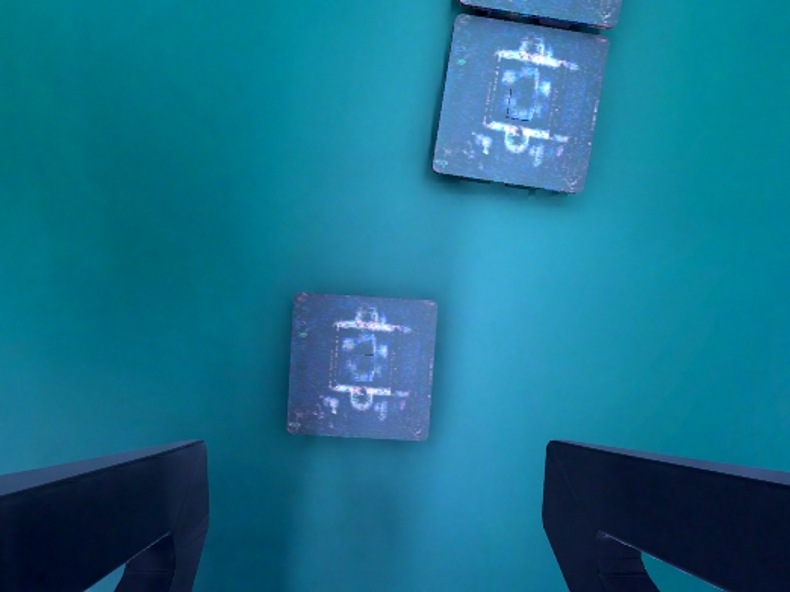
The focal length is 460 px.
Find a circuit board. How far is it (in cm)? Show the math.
Position in the image: (350, 389)
Edges: (290, 362), (432, 370)
Size in pixels = √((432 - 290)² + (370 - 362)²) = 142 px
Actual size ≈ 3.8 cm
Distance = focal length × actual size / size in pixels = 460 × 3.8 / 142 = 12.3 cm
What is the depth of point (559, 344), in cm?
12.6
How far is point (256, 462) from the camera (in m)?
0.13
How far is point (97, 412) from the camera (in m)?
0.13
